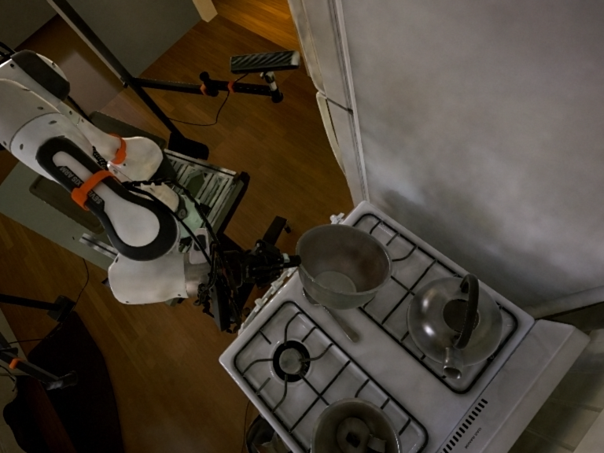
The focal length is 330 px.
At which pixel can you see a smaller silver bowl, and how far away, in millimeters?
(327, 433), 727 millimeters

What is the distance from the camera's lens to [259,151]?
91.07 inches

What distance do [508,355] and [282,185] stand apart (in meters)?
1.629

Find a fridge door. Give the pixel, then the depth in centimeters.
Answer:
(347, 160), 107.9 centimeters

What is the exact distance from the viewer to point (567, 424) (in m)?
0.632

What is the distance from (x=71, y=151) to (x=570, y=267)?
937 mm

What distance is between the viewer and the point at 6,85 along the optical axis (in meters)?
0.560

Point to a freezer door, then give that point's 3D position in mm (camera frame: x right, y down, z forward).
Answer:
(328, 42), at (51, -357, 646)

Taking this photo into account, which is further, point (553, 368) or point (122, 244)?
point (553, 368)

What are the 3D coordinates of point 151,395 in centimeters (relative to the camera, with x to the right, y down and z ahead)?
(-83.0, 93.4, 183.2)

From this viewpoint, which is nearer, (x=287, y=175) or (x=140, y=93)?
(x=140, y=93)

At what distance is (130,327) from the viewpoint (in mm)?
2022

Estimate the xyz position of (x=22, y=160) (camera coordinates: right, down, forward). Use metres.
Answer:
(-0.478, -0.114, 0.568)

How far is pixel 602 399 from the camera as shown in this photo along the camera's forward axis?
0.590 m

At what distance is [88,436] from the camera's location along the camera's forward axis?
1.814 m

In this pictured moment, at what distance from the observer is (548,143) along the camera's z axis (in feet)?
1.535

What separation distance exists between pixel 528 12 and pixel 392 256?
63.8 cm

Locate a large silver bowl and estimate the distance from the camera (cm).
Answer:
(347, 273), 84.3 cm

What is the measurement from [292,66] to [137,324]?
1.848 metres

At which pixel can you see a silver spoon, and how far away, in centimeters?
[350,334], 83.6 centimeters

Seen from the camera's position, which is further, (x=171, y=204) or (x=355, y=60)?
(x=171, y=204)

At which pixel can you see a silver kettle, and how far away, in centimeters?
(445, 336), 65.7 centimeters

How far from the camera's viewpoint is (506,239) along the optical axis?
0.761 meters
